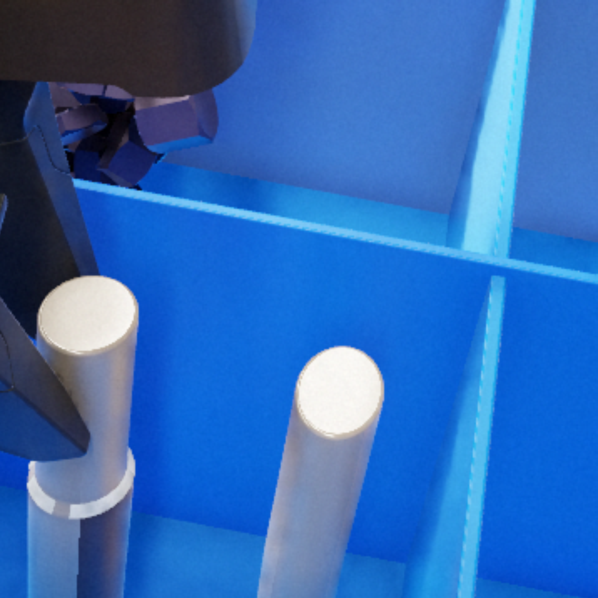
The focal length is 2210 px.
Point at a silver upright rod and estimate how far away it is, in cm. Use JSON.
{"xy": [308, 567], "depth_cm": 39.5}
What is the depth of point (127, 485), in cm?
40.2
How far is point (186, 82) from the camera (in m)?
0.281
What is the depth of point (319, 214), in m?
0.559
